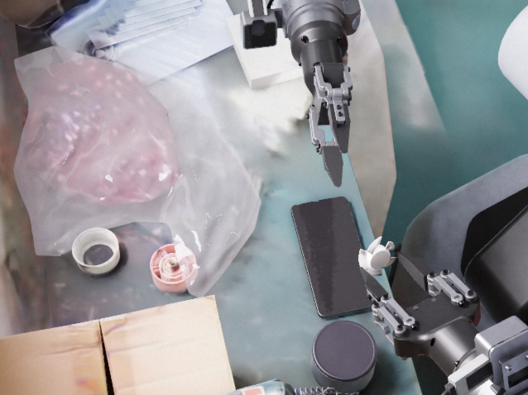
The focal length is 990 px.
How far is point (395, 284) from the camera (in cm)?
171.4
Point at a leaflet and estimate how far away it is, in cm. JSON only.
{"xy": [98, 31], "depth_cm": 137.1}
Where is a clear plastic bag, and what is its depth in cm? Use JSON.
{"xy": [175, 165], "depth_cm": 121.8}
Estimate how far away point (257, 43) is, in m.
1.208
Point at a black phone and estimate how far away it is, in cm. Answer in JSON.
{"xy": [314, 226], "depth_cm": 124.1}
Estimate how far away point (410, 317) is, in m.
0.920
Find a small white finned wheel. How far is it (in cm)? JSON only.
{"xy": [382, 256], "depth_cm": 100.6}
